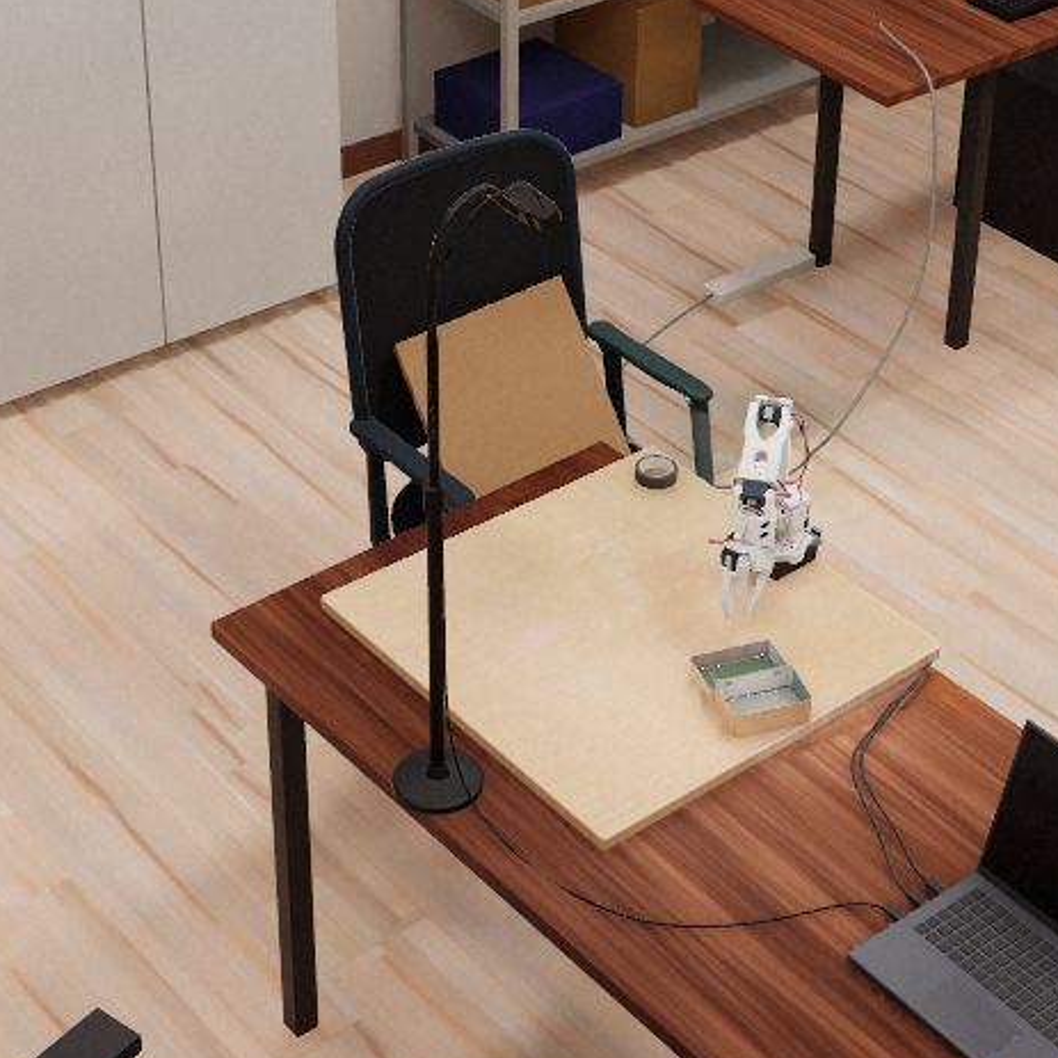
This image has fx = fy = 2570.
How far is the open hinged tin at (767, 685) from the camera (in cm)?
339.9
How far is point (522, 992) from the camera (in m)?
3.93
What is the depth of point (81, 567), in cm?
481.2
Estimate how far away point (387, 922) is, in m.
4.05
